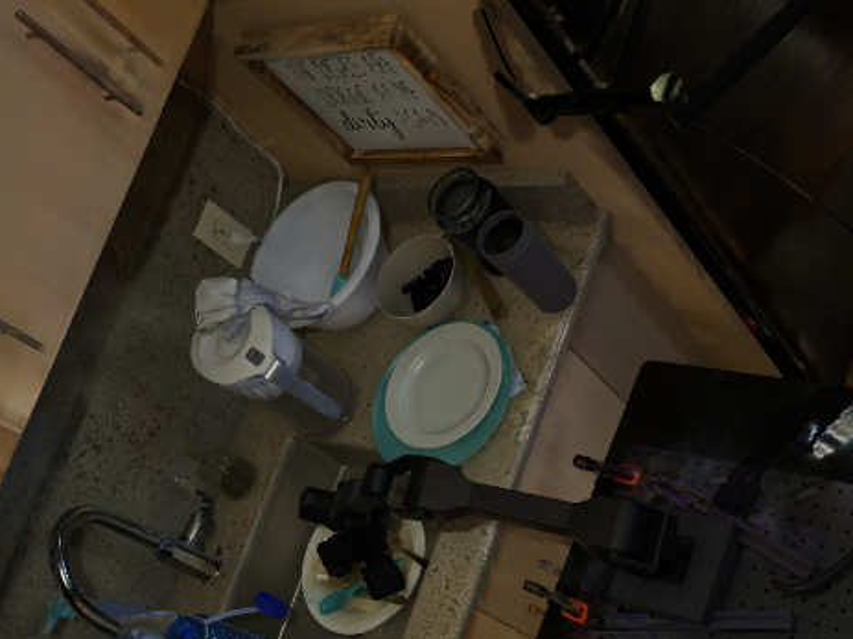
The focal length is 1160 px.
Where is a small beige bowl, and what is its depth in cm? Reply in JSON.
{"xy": [393, 269], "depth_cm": 199.4}
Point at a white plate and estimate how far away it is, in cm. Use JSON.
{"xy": [459, 383], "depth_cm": 187.8}
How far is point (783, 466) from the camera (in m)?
1.589
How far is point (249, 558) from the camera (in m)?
2.044
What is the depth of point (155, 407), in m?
2.018
